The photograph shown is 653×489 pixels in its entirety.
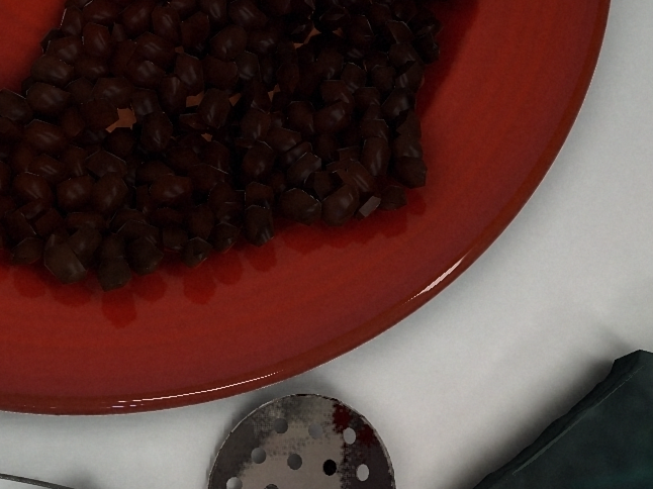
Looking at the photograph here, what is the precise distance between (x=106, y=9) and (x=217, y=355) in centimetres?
9.1

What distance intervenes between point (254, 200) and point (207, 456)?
6.0 centimetres

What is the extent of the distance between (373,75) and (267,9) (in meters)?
0.03

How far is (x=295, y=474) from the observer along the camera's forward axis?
238mm

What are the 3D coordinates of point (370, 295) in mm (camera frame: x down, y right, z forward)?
(11, 10, 236)

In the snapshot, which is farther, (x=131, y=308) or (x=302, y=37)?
(x=302, y=37)

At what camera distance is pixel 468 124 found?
255mm

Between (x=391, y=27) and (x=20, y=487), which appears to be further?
(x=391, y=27)

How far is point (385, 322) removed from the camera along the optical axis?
0.767 feet

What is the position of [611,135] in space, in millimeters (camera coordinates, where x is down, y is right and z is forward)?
(-29, 75, 280)

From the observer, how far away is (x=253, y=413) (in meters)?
0.24

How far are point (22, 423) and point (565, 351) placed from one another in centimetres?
13.1

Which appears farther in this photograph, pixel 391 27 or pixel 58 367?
pixel 391 27

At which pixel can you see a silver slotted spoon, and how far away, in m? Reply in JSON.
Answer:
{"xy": [364, 452], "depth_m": 0.231}

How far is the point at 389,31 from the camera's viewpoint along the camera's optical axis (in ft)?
0.86

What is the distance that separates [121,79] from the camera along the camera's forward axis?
9.91 inches

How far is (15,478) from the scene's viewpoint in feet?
0.77

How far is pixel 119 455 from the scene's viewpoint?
0.794 feet
